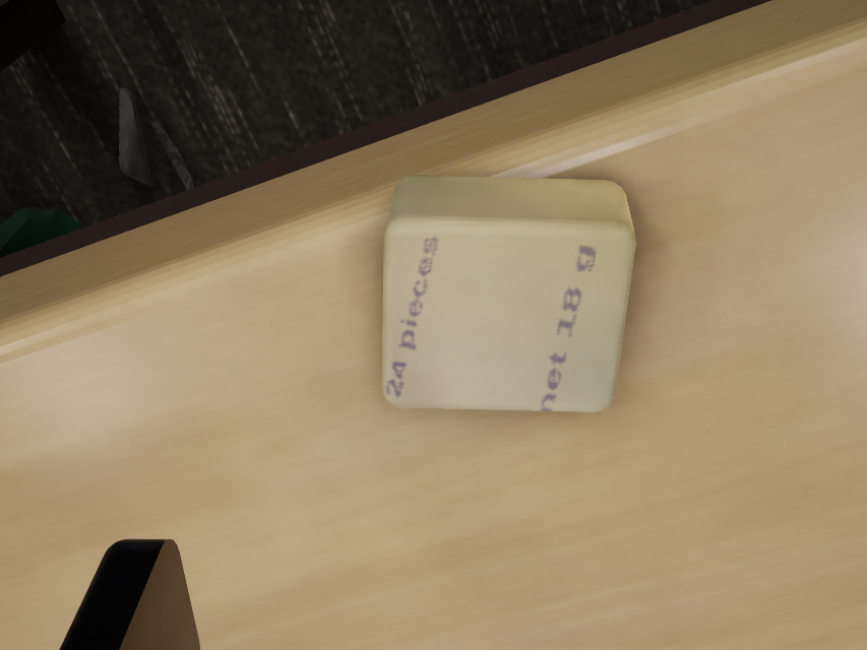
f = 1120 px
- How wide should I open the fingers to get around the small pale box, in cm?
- 4.3 cm
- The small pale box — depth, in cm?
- 19.2 cm
